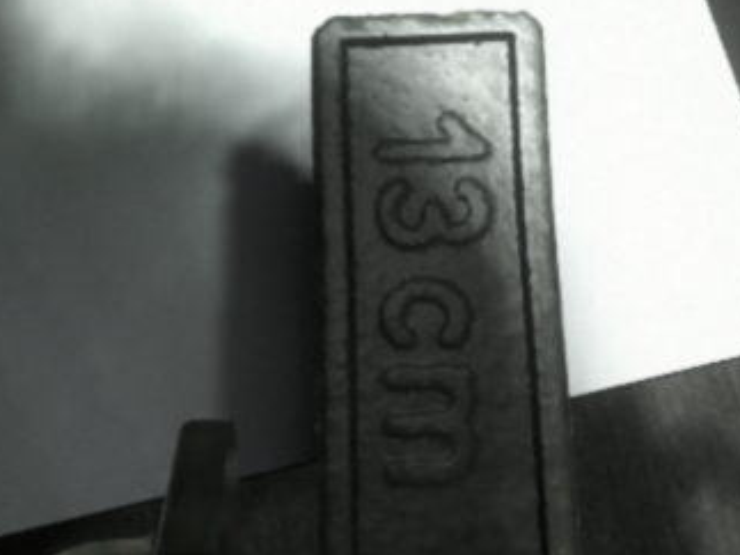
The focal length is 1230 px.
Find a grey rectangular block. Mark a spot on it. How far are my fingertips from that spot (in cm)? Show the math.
Where the fingertips would meet: at (552, 435), depth ≈ 17.0 cm
Grey rectangular block: at (454, 418), depth ≈ 24.3 cm
Forward = object depth − fingertip depth = 24.3 − 17.0 = 7.3 cm
Right of the fingertips ≈ -0.3 cm
Down from the fingertips ≈ 0.4 cm
Total distance = √(forward² + right² + down²) = √(7.3² + (-0.3)² + 0.4²) = 7.3 cm
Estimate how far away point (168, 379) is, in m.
0.276
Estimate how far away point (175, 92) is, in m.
0.295
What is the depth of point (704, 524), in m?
1.209
